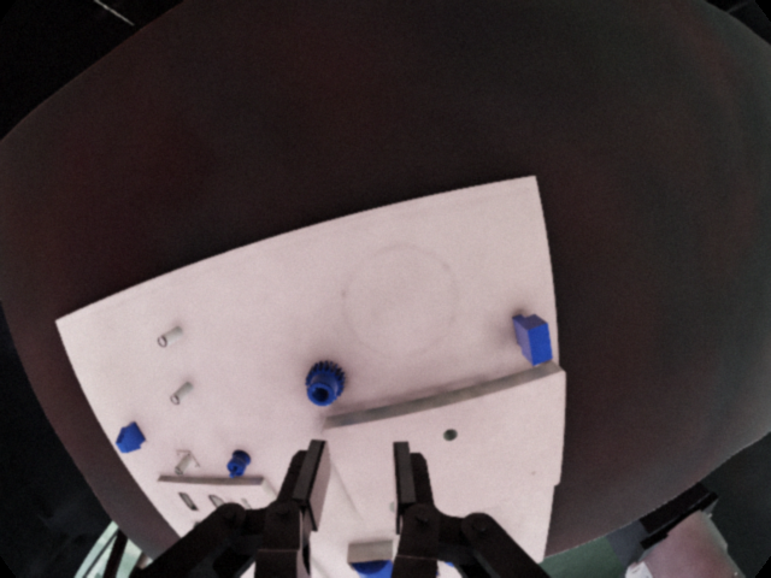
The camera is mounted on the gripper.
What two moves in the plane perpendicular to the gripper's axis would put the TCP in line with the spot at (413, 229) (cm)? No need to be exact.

right: 3 cm, then up: 10 cm

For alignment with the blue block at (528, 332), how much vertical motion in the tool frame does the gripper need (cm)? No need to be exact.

up: 5 cm

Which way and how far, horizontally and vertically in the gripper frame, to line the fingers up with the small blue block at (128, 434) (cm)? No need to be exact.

left: 19 cm, then down: 5 cm

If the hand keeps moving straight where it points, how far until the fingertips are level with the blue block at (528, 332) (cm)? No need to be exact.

3 cm

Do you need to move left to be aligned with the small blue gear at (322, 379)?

yes

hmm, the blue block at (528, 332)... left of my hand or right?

right

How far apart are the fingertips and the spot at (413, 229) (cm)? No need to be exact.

12 cm

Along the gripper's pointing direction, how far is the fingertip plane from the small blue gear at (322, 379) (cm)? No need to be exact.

4 cm

